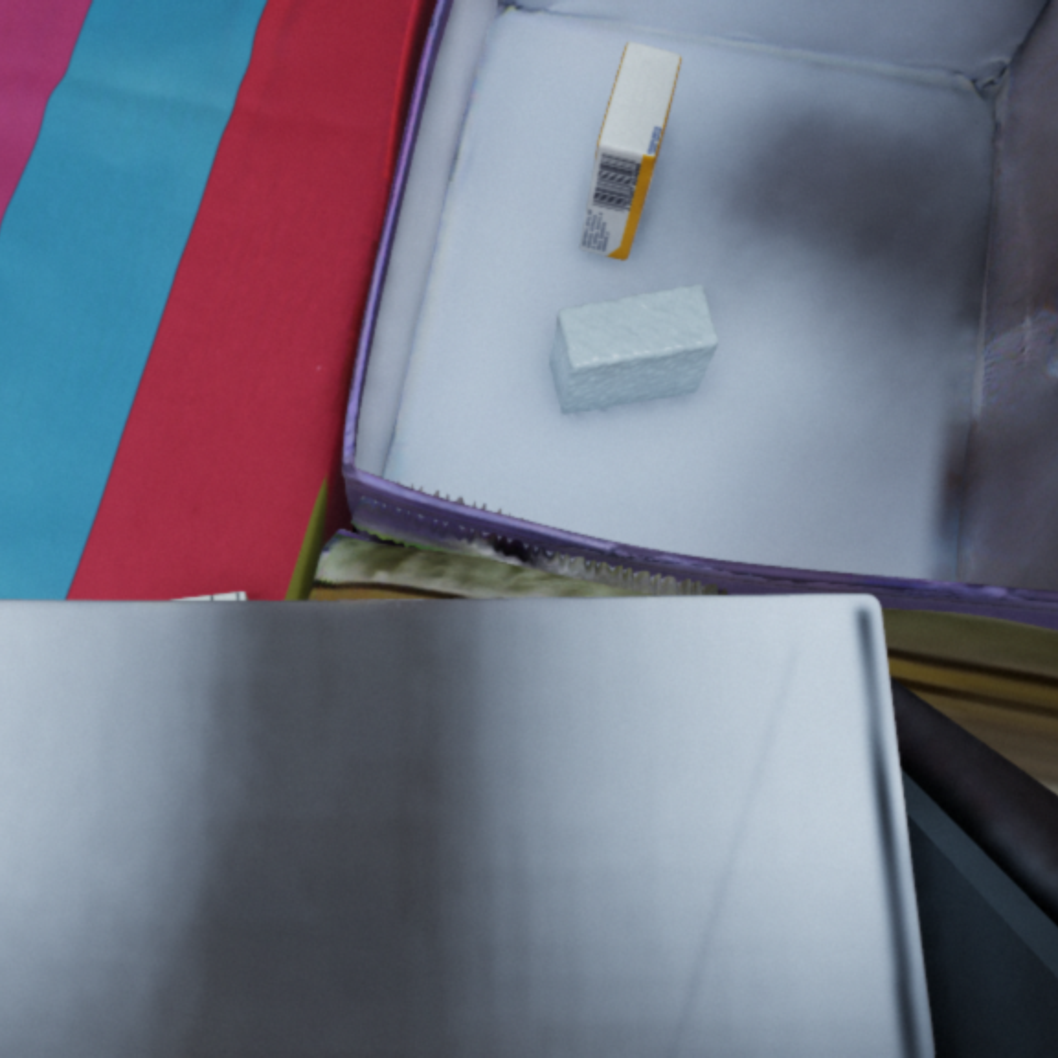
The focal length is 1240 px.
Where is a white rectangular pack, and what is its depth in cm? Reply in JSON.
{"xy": [627, 125], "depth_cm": 47.2}
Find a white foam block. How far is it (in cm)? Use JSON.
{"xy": [636, 344], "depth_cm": 47.3}
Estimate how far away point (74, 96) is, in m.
0.445
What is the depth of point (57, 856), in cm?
6.2
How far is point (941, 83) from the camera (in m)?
0.567
